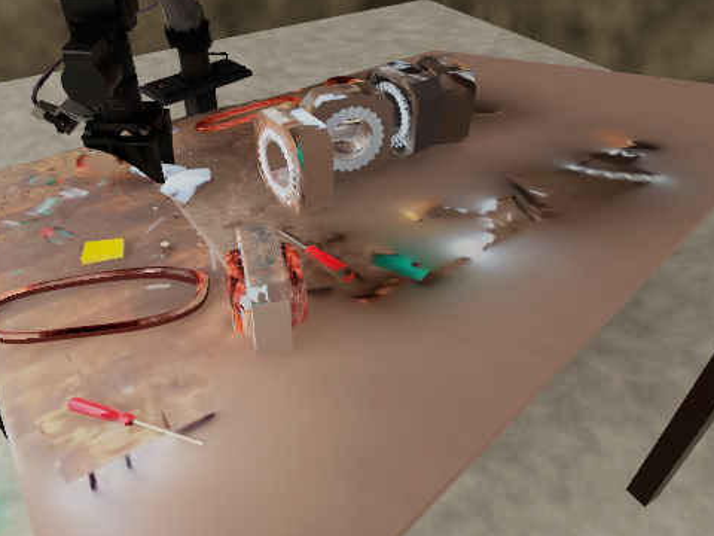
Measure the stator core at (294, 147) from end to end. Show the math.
Real span ≈ 16.6 cm
Edges: (291, 101), (300, 215)
Span in the image = √((300 - 291)² + (215 - 101)²) = 114 px
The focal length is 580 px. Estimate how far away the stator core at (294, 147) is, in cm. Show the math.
Depth = focal length · real span / span in the image = 580 · 16.6 / 114 = 84.5 cm
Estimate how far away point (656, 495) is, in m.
1.314
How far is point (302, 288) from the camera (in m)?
0.618
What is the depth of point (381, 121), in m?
0.896
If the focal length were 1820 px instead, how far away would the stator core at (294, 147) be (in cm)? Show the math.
Depth = focal length · real span / span in the image = 1820 · 16.6 / 114 = 265.0 cm
